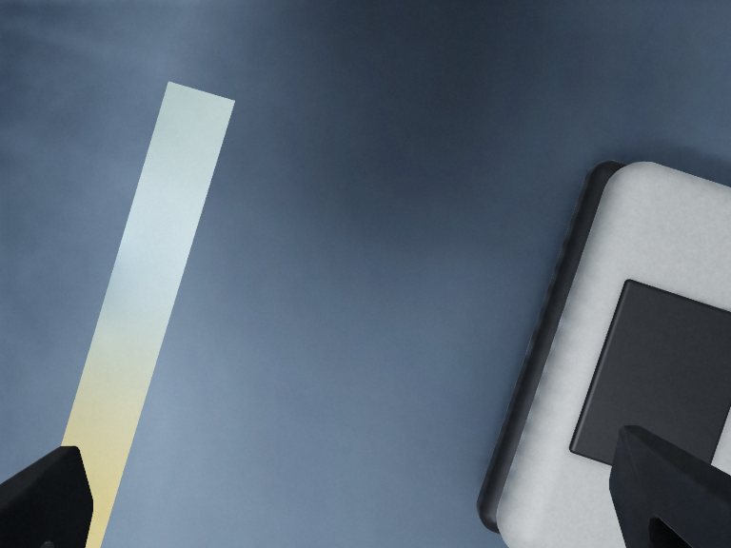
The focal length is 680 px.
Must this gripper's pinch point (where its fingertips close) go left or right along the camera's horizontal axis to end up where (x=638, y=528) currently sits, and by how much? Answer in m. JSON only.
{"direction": "right", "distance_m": 0.045}

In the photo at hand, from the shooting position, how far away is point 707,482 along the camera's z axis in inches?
3.49

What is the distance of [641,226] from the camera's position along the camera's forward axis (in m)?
0.740

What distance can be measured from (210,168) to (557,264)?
0.486m

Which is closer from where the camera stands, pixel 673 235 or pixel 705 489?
pixel 705 489

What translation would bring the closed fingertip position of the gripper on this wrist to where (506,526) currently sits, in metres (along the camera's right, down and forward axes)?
(0.161, 0.253, 0.651)

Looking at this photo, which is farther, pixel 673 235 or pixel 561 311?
pixel 561 311

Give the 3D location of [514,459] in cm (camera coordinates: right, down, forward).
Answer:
(17.5, 21.7, 79.8)

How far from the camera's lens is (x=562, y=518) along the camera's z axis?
74.4 cm

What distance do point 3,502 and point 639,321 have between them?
2.397 ft

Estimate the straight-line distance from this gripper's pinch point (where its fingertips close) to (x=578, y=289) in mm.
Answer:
700

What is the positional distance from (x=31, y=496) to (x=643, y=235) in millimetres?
738

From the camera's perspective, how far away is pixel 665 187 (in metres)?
0.739

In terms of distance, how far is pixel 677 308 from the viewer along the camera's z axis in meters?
0.732

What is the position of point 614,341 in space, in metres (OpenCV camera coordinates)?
(0.269, 0.073, 0.734)

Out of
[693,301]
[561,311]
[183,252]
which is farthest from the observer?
[183,252]

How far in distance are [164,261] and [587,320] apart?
567 mm

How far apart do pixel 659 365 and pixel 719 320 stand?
8.1 cm

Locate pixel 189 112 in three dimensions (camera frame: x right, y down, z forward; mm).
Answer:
(-245, -225, 946)

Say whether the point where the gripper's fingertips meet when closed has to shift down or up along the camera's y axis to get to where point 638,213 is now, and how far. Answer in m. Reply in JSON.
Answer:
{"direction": "up", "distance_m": 0.098}

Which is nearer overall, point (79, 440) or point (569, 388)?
point (569, 388)

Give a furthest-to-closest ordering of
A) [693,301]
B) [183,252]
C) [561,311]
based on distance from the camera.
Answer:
1. [183,252]
2. [561,311]
3. [693,301]

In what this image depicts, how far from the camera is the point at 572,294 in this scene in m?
0.781

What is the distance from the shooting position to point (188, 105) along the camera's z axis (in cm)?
94.6

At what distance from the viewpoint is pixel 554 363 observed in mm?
770

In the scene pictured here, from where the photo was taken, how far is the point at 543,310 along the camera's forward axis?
0.861 m

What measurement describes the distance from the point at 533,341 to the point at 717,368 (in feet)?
0.689
